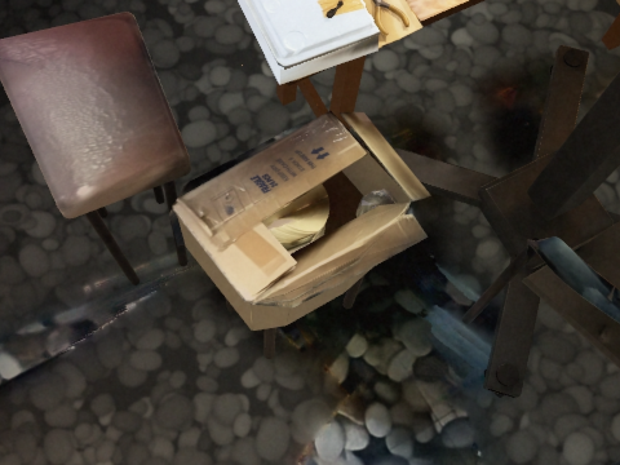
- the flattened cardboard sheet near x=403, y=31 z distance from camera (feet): 5
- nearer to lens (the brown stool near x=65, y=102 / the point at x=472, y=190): brown stool near x=65, y=102
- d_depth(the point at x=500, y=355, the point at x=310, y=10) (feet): 2
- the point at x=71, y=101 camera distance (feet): 5
